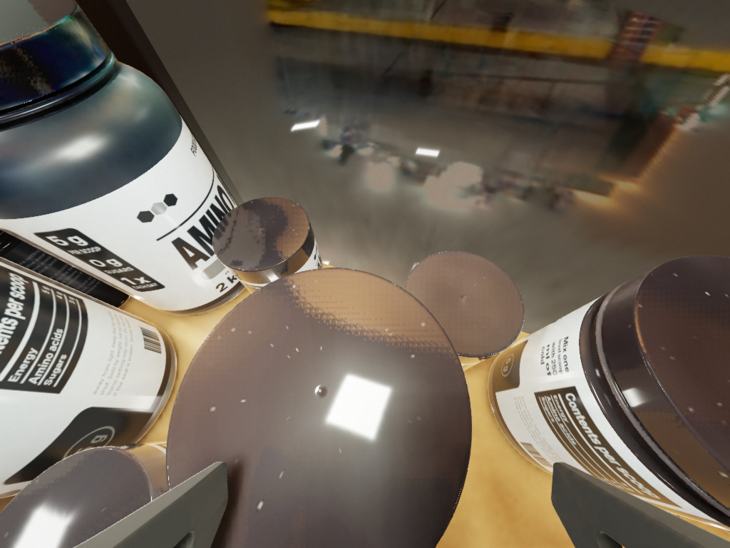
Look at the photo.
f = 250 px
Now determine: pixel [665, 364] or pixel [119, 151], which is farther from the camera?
Pixel [119, 151].
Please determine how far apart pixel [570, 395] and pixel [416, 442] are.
117 millimeters.
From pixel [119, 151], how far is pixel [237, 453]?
197 millimeters.
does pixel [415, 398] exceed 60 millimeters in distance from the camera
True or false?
True.
